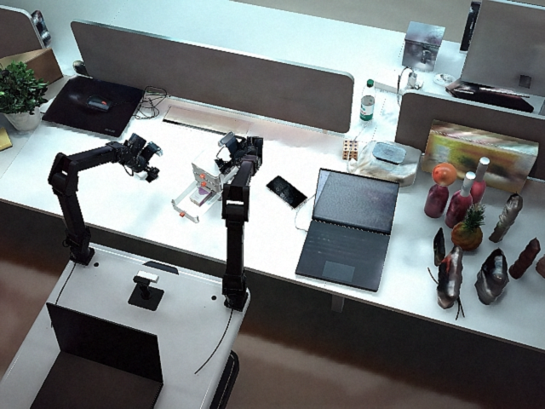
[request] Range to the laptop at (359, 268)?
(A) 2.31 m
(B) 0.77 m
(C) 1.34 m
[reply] (A)
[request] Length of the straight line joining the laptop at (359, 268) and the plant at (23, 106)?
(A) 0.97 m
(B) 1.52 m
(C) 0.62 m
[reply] (B)
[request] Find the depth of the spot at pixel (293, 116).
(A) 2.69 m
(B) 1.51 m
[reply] (A)
